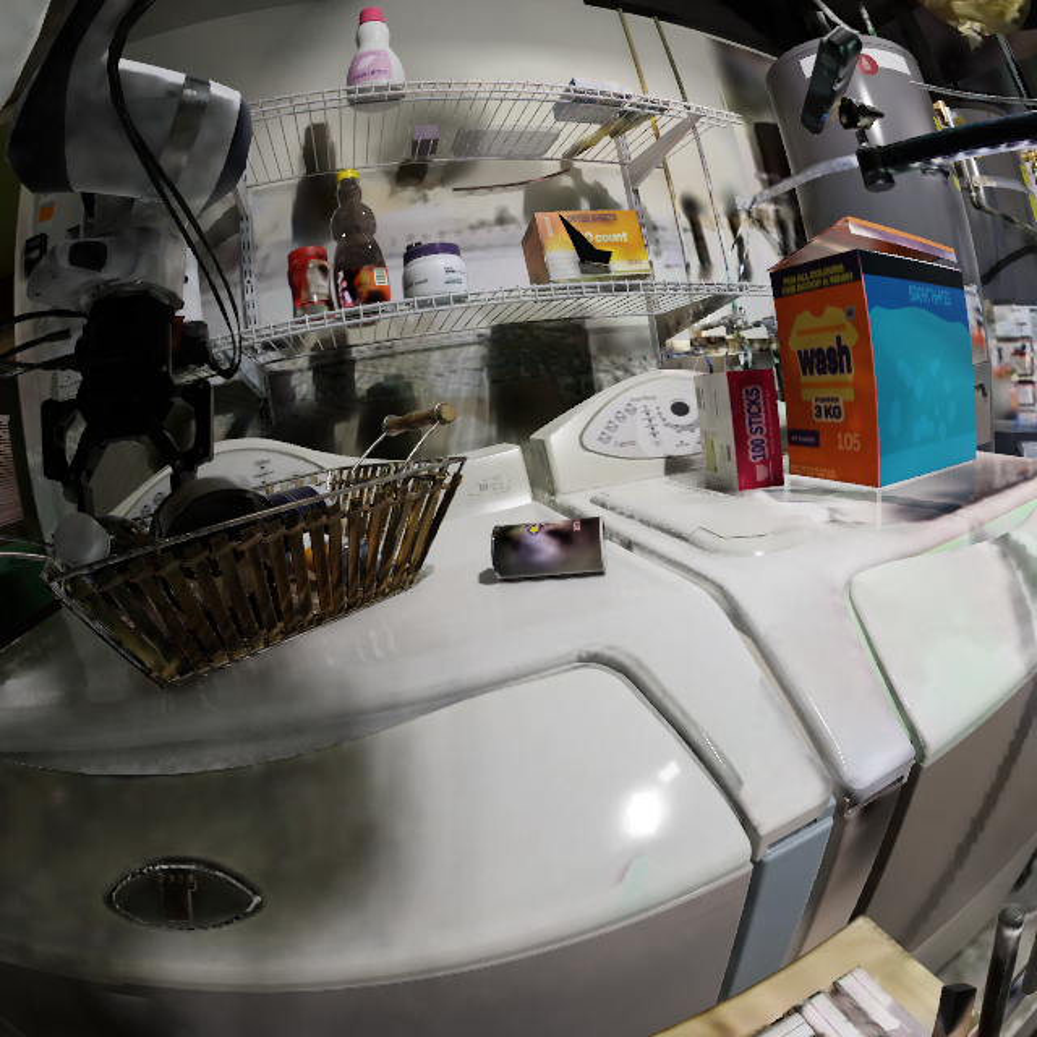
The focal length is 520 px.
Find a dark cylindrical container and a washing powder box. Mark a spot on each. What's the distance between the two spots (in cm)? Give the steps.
Dark cylindrical container: pixel (529, 545), depth ≈ 40.1 cm
Washing powder box: pixel (888, 318), depth ≈ 46.4 cm
Difference across the image ≈ 48.3 cm
Depth difference = 46.4 - 40.1 = 6.3 cm
Total distance = sqrt(difference across the image^2 + depth difference^2) = sqrt(48.3^2 + 6.3^2) = 48.7 cm
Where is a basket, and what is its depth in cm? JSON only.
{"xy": [135, 648], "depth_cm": 25.1}
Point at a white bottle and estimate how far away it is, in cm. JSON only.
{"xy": [363, 64], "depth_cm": 59.3}
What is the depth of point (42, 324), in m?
0.738
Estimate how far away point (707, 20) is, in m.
0.984
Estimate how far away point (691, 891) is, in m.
0.199
